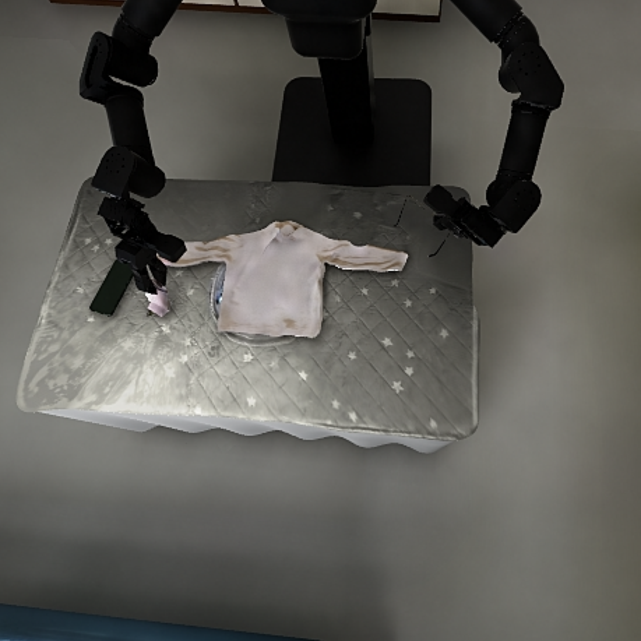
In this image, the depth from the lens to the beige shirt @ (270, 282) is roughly 4.6 ft.
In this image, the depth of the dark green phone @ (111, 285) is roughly 4.7 ft.
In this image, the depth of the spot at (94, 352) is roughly 4.6 ft.
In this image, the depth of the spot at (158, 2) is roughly 3.4 ft.
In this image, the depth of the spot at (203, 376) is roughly 4.4 ft.
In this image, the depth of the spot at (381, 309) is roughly 4.4 ft.
